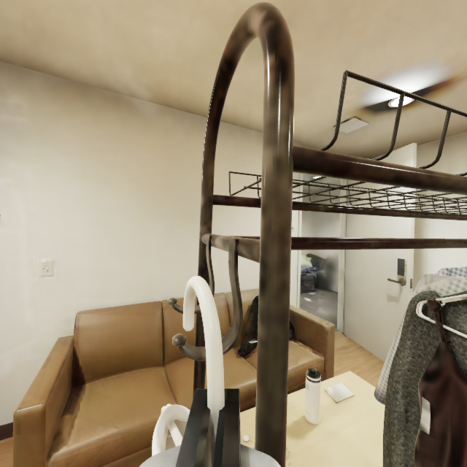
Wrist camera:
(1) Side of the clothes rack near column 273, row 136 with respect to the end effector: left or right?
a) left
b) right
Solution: b) right
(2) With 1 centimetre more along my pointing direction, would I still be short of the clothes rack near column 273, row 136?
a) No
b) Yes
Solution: b) Yes
